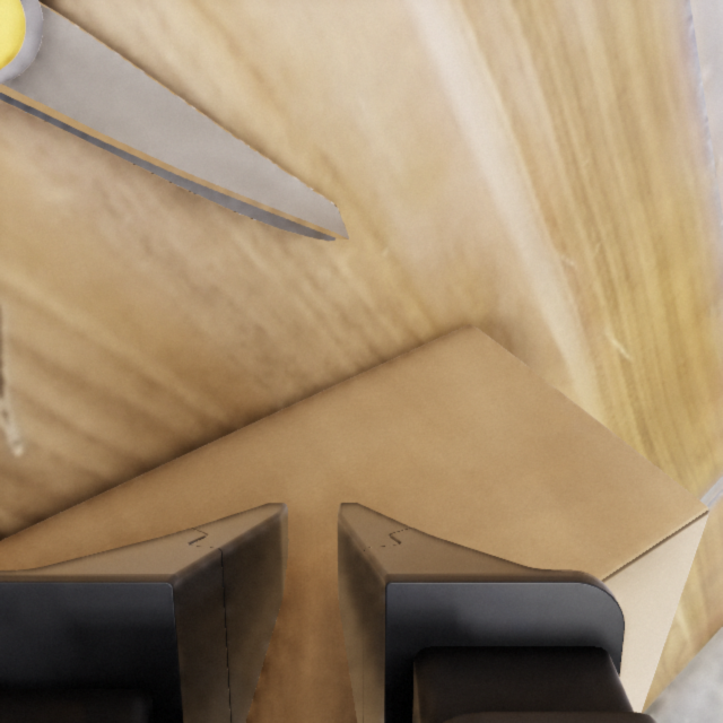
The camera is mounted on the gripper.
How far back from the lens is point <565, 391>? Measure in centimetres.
31.8 centimetres
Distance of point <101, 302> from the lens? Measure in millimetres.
180 millimetres
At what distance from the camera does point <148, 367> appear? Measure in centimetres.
19.7 centimetres
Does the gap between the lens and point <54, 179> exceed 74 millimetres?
yes
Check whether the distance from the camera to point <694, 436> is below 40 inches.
yes
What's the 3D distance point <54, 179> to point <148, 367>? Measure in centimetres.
5.1 centimetres
